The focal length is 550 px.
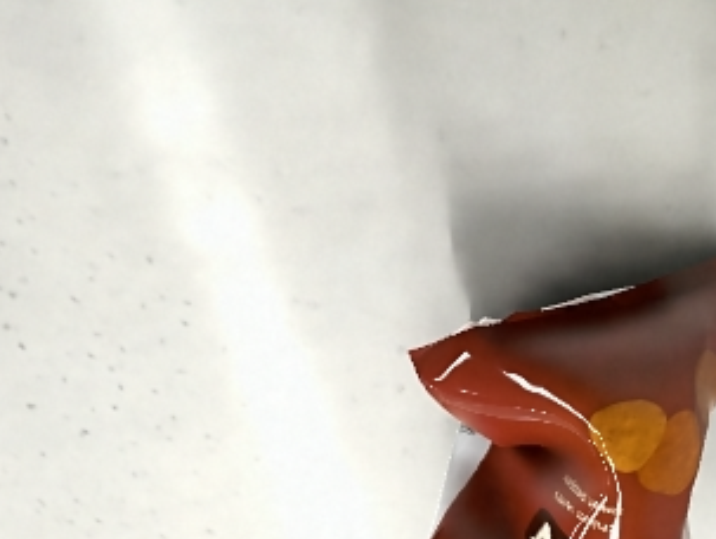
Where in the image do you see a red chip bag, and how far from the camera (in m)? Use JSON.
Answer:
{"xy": [601, 452], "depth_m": 0.147}

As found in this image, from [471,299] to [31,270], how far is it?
15.4 cm

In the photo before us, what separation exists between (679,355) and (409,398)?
0.10 m

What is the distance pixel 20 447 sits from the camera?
0.786ft

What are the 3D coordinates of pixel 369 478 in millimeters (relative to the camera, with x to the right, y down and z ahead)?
(7, 90, 231)

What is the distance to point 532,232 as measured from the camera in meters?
0.19

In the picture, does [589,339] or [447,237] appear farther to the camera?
[447,237]

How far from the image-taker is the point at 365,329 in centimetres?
21.1

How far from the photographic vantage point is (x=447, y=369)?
0.540ft

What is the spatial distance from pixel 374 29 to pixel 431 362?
0.10 m

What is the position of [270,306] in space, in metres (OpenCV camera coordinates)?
(-0.029, 0.015, 0.211)

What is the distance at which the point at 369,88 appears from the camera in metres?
0.19

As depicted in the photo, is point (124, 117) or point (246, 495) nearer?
point (124, 117)

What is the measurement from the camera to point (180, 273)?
0.692 ft

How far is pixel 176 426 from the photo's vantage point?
0.757 feet

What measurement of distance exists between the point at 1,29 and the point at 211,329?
10.8cm

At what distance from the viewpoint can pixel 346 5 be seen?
18.0 cm

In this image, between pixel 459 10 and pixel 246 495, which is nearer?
pixel 459 10
